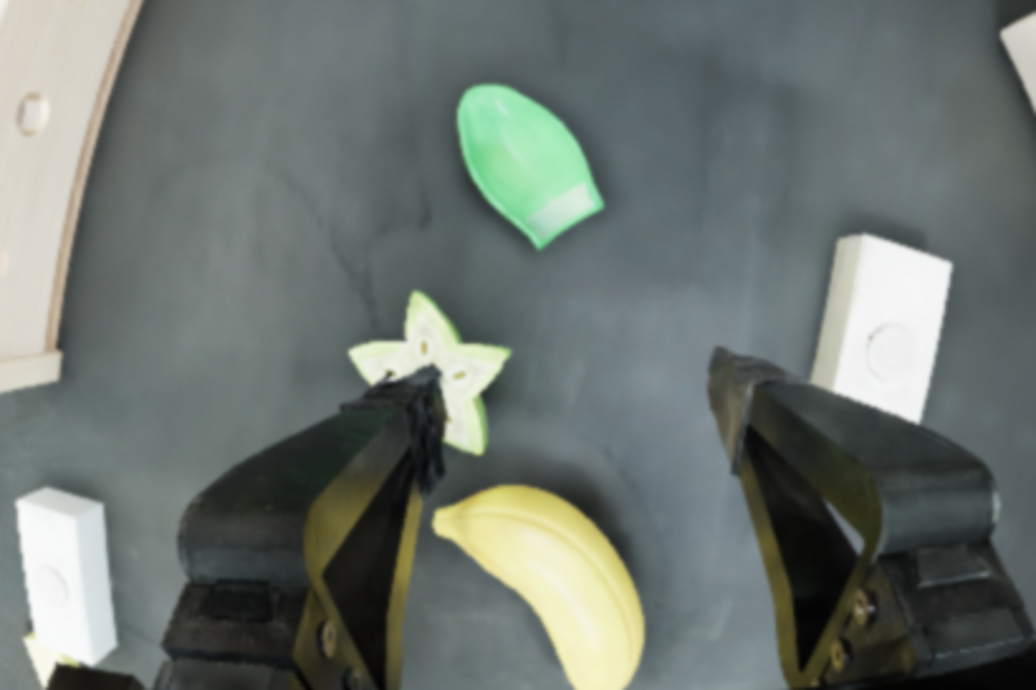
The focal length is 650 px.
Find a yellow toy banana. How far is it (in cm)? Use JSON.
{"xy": [587, 612], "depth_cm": 19.6}
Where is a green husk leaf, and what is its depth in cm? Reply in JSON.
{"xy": [521, 155], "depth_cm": 19.8}
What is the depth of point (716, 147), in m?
0.20
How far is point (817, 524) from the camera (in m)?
0.11
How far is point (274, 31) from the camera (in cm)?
19.2
